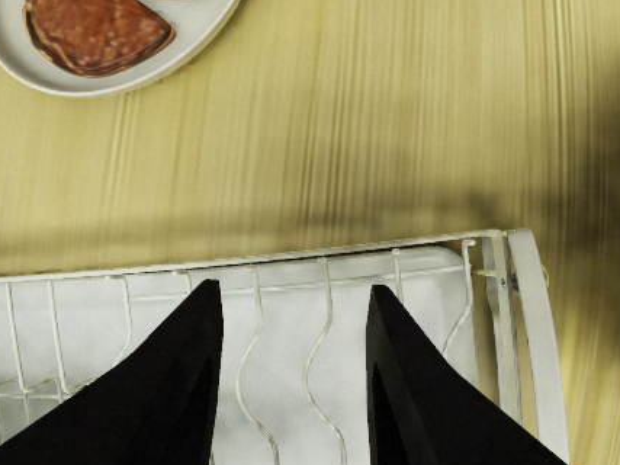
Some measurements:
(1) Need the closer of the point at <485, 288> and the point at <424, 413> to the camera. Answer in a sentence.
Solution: From the camera's viewpoint, the closer of the point at <485, 288> and the point at <424, 413> is the point at <424, 413>.
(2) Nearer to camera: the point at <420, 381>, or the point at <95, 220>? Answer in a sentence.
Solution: Out of the point at <420, 381> and the point at <95, 220>, closest to the camera is the point at <420, 381>.
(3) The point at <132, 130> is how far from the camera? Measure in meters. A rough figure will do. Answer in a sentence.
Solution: The point at <132, 130> appears at a camera distance of 0.35m.
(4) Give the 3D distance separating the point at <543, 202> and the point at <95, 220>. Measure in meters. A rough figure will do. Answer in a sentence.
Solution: Taking depth into account, the point at <543, 202> and the point at <95, 220> are 0.29m apart.
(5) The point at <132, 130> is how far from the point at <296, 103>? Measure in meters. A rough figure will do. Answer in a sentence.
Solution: The 3D distance between the point at <296, 103> and the point at <132, 130> comes to 0.11m.
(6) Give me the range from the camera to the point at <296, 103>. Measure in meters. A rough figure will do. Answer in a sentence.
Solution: Looking through the camera, the point at <296, 103> is about 0.34m away.
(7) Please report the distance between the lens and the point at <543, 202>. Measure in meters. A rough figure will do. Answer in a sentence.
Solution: The camera sees the point at <543, 202> at a depth of 0.33m.
